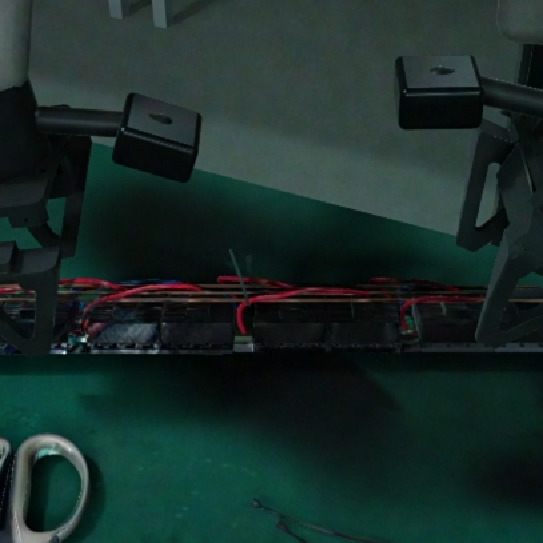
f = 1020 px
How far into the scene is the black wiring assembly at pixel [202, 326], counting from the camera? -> Around 60.3 cm.
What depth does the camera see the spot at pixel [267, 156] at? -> Depth: 228.7 cm.
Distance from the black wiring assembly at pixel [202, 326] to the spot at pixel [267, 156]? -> I'd say 170.8 cm.
